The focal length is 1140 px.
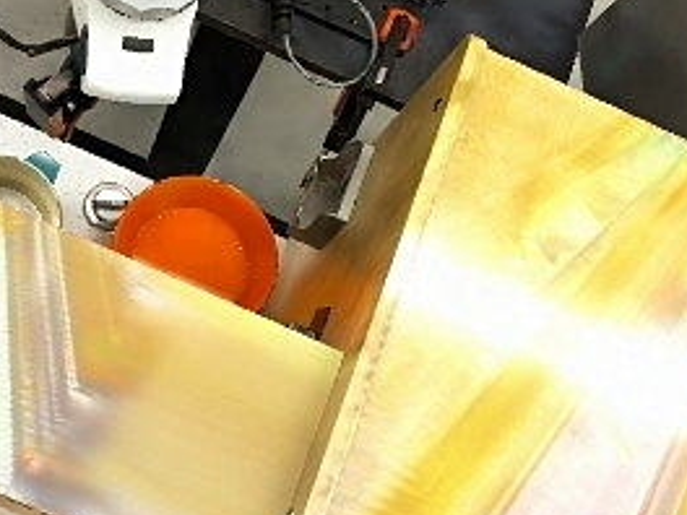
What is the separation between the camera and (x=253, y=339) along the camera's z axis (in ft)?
2.269

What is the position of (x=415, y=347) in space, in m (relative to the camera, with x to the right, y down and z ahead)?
(0.041, 0.054, 0.701)

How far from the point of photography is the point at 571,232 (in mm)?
756

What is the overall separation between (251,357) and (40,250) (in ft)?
0.469

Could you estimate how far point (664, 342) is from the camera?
2.473 feet

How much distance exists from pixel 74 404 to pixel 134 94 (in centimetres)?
20.6

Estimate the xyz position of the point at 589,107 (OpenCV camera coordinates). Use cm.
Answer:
(15.6, -9.7, 78.7)

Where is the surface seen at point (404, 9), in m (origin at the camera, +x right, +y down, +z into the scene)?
(0.054, -0.233, 1.100)

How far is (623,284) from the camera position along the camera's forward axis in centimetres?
75.6

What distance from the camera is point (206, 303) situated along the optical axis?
0.689 metres

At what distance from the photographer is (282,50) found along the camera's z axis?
106.5 cm

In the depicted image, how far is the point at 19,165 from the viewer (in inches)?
40.88

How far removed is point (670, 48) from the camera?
0.979m

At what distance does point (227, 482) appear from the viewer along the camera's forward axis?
66.2 cm
